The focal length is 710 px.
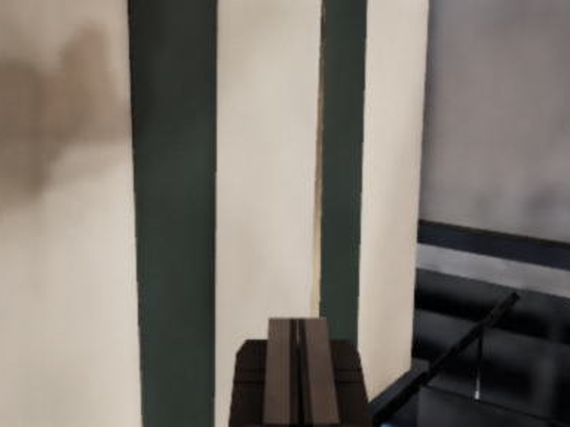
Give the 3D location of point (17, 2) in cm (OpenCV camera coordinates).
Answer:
(-7.8, -6.2, 20.7)

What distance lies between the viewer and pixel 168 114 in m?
0.263

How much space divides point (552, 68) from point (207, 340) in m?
0.250

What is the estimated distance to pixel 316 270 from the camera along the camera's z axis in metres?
0.371

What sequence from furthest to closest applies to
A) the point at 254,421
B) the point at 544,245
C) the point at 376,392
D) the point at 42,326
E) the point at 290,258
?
the point at 376,392 → the point at 544,245 → the point at 290,258 → the point at 42,326 → the point at 254,421

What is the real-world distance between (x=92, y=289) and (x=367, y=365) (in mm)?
231

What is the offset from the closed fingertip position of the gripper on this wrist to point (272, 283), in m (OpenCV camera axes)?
(-0.009, -0.002, 0.176)

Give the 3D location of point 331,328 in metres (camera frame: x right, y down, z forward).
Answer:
(0.025, 0.063, 0.388)

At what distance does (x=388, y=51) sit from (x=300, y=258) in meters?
0.132

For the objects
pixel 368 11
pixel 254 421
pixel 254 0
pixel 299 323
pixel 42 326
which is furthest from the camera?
pixel 368 11

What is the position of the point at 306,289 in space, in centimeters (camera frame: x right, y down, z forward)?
(1.1, 4.0, 36.8)

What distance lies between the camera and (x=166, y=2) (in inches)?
9.96

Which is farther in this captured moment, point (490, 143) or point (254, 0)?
point (490, 143)

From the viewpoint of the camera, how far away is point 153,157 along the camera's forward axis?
26.1 centimetres

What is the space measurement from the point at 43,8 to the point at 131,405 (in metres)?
0.149

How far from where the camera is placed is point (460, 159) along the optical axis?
0.447 metres

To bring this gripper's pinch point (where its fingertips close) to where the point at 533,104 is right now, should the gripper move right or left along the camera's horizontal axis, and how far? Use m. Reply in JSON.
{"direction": "right", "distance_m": 0.141}

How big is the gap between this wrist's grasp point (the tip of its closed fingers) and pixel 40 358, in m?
0.109

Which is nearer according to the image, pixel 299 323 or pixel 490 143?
pixel 299 323

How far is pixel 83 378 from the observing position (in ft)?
0.828

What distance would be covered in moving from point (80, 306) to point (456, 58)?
287 mm

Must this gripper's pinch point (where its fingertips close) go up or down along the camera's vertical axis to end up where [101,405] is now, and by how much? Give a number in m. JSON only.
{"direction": "down", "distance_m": 0.035}

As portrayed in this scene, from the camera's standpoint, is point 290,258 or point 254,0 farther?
point 290,258

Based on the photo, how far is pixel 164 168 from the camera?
10.47 inches

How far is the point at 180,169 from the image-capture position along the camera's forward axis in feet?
0.896

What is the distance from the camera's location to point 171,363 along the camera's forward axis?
0.946ft
